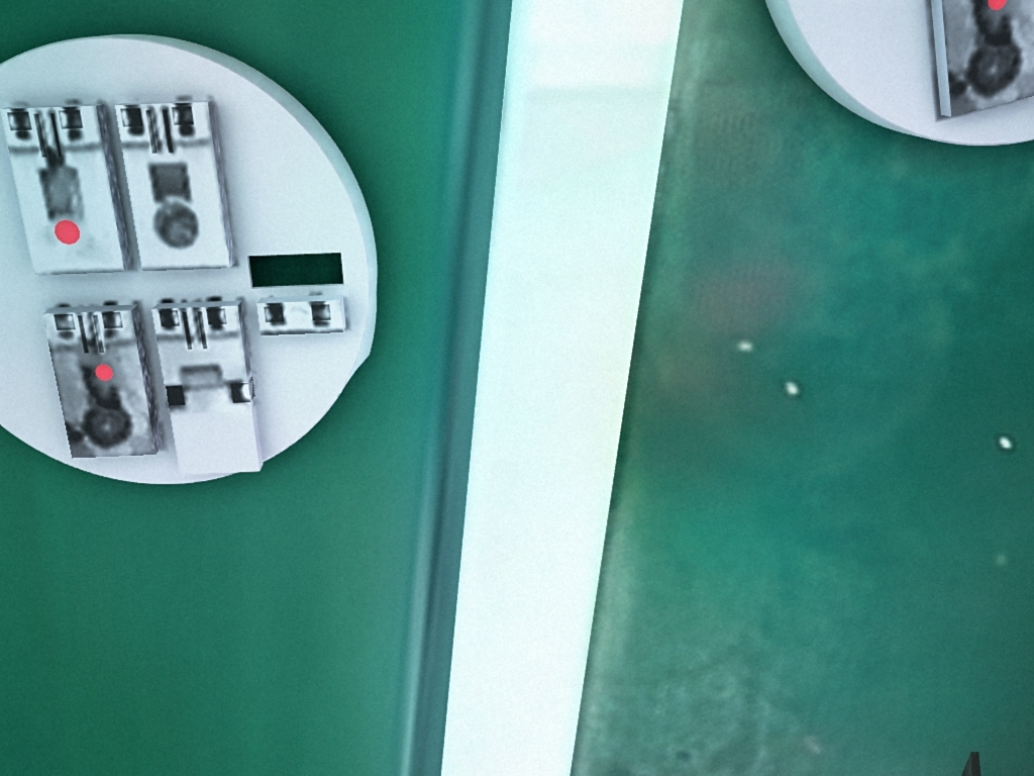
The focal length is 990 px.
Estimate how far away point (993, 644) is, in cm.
28.7
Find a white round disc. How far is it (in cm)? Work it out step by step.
Position in the image: (111, 223)
Edges: (188, 41), (188, 482)
Size in pixels = 482 - 41 = 441 px
True size ≈ 10.2 cm
Depth = focal length · true size / size in pixels = 990 · 10.2 / 441 = 22.9 cm
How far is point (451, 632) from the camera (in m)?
0.284
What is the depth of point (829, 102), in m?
0.231
